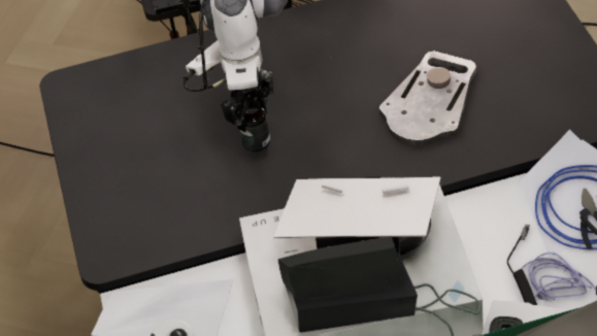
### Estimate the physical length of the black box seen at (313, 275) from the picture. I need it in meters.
0.22 m

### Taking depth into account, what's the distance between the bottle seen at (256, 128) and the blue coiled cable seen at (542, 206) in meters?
0.64 m

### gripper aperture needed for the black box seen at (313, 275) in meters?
0.10 m

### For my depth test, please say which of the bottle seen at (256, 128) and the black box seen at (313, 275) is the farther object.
The bottle

